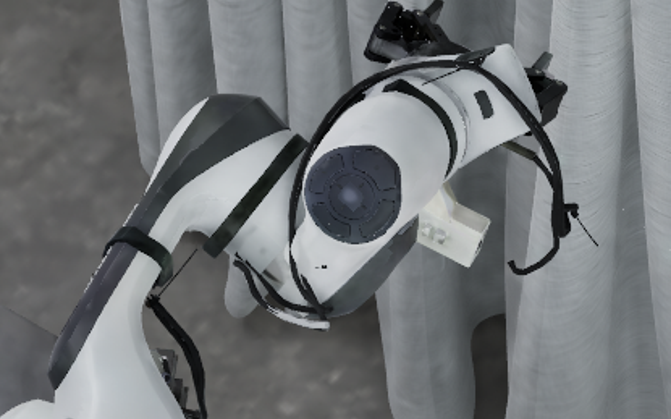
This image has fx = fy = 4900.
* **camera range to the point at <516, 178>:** 4.5 m
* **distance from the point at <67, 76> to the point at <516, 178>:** 0.9 m
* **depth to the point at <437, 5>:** 3.7 m
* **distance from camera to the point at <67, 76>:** 5.3 m
